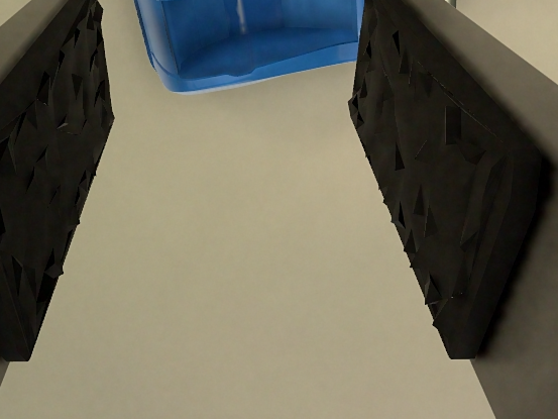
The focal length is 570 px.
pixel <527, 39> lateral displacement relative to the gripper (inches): right by 4.4
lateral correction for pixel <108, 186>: left
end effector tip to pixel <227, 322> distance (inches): 8.9
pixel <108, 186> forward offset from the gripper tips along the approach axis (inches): 4.9
